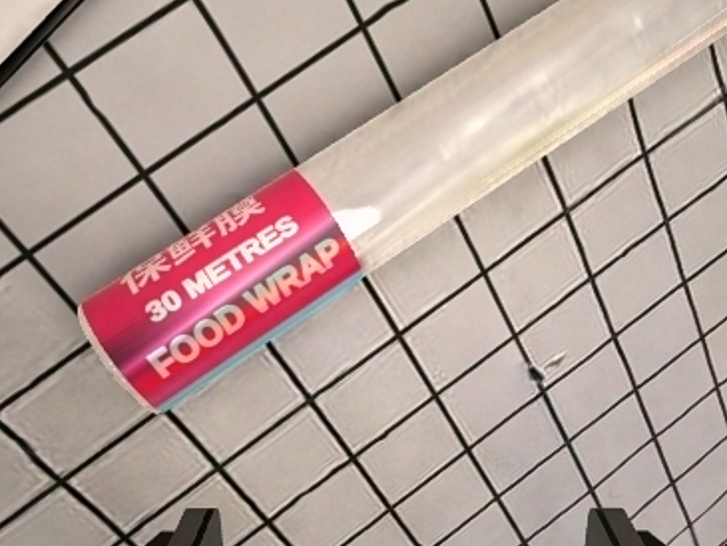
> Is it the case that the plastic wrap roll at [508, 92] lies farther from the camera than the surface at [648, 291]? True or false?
False.
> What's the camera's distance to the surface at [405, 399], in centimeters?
31.9cm or so.
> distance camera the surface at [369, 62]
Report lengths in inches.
It's about 10.7in away.
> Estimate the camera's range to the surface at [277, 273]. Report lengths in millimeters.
Approximately 233mm.
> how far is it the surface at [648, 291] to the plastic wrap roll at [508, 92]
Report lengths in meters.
I'd say 0.159m.
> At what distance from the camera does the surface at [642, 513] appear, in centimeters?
Approximately 39.7cm.
